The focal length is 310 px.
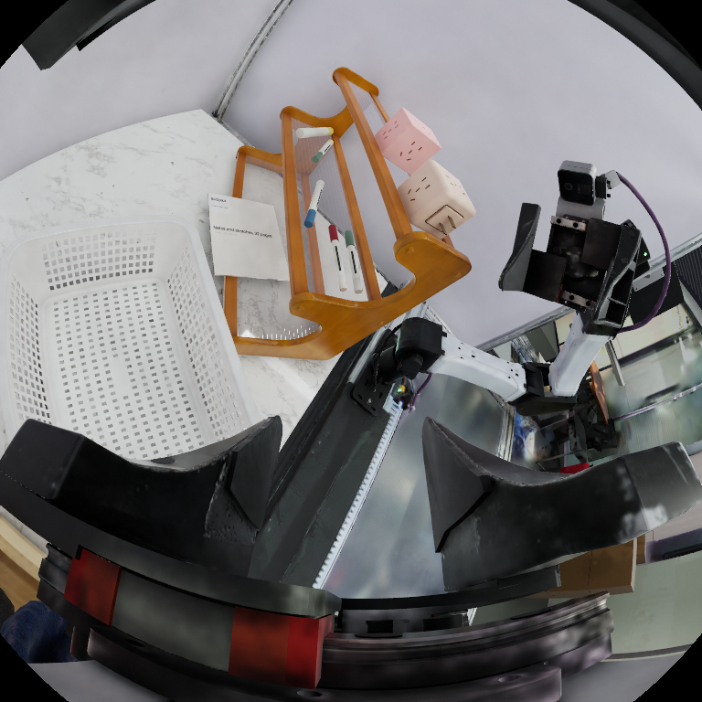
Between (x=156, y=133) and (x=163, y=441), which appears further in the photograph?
(x=156, y=133)

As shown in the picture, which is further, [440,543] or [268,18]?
[268,18]

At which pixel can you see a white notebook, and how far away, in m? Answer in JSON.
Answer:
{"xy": [242, 226], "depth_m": 0.498}

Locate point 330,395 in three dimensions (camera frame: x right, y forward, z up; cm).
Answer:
(-3.6, 53.4, -7.7)

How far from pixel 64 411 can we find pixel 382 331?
59.3 cm

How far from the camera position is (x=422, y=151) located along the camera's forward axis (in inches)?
13.24

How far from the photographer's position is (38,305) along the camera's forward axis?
0.26 meters

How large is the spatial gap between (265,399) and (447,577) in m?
0.39

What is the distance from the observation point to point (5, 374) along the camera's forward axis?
159 millimetres

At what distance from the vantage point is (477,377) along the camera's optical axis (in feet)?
1.72

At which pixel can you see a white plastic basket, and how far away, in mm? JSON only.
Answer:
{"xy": [172, 228], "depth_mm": 340}

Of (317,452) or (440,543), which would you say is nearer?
(440,543)

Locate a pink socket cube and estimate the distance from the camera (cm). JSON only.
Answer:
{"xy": [414, 142], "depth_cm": 32.4}

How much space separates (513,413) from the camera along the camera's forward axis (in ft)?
3.11

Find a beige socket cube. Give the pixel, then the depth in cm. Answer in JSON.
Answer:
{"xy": [421, 201], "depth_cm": 28.5}

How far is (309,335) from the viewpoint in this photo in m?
0.45

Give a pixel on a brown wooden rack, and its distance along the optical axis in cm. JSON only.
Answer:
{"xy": [266, 324], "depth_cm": 46.7}

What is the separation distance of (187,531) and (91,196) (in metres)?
0.59

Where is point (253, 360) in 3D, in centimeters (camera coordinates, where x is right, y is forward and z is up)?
(-14.9, 45.8, -1.5)

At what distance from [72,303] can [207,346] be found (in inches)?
8.71

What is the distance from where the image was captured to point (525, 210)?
10.89 inches

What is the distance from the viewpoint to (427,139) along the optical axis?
319mm
